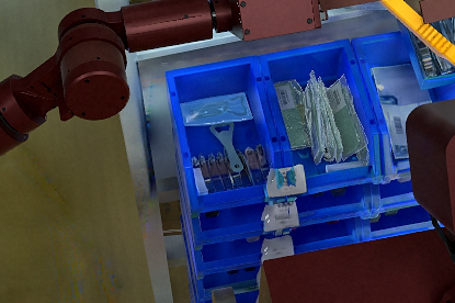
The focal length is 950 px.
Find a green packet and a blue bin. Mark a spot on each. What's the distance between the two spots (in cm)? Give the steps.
Green packet: pixel (313, 116), depth ≈ 123.3 cm
Blue bin: pixel (322, 65), depth ≈ 126.1 cm
Gap in the image plane ≈ 7.0 cm
Depth gap = 126.1 − 123.3 = 2.8 cm
Distance = √(gap in the image plane² + depth gap²) = √(7.0² + 2.8²) = 7.5 cm
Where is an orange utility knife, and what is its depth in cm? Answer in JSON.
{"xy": [430, 37], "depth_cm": 94.0}
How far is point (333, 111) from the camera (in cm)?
124.8
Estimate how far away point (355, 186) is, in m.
1.304
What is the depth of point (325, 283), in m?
0.698
